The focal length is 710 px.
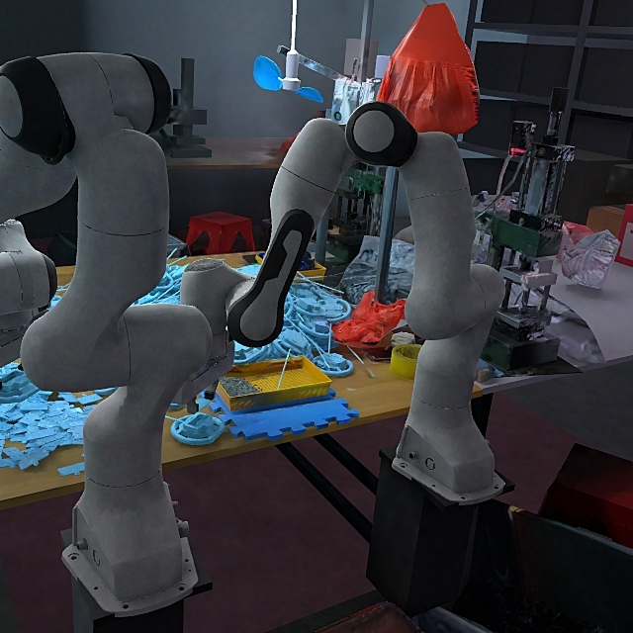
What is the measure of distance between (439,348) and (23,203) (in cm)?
74.5

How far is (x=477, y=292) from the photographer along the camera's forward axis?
4.059 ft

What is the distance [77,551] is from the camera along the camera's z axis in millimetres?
1064

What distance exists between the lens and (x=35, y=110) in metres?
0.780

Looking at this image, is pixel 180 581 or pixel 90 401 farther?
pixel 90 401

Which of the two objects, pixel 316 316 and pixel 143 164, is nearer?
pixel 143 164

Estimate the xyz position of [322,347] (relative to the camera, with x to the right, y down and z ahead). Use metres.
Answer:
(0.017, 0.081, 1.858)

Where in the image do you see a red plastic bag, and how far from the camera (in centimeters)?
[372, 330], 184.8 centimeters

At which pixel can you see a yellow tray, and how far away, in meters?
(301, 369), 1.720 meters

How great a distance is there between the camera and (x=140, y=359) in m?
0.945

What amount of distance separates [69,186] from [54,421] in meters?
0.591

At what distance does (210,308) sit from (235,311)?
0.083 metres

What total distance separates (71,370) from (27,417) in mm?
574

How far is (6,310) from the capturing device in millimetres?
1104

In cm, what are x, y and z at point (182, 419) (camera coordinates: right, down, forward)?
(-27.5, 21.2, 145.9)

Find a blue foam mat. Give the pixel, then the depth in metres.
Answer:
(250, 422), 1.473 metres

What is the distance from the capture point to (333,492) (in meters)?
2.296

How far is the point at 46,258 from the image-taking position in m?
1.142

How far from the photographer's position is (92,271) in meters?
0.871

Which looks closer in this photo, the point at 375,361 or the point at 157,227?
the point at 157,227
